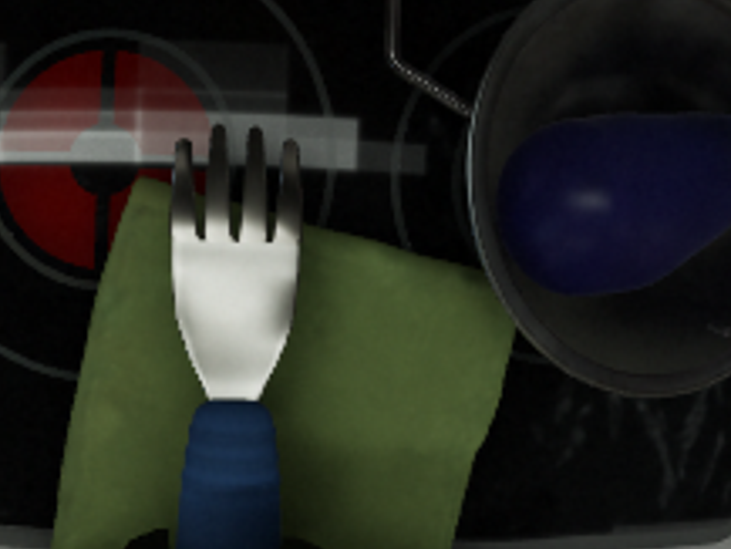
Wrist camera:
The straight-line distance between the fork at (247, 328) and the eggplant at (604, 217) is 7.3 centimeters.
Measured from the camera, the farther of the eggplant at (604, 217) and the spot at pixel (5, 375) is the spot at pixel (5, 375).
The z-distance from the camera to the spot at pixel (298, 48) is 17.3 centimeters.
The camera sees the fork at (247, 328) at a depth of 14.8 centimeters.
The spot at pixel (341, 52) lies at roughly 17.5 centimeters from the camera.
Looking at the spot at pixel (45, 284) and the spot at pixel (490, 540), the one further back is the spot at pixel (490, 540).
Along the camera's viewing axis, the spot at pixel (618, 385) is 16.6 centimeters out.
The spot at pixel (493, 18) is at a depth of 18.0 centimeters.
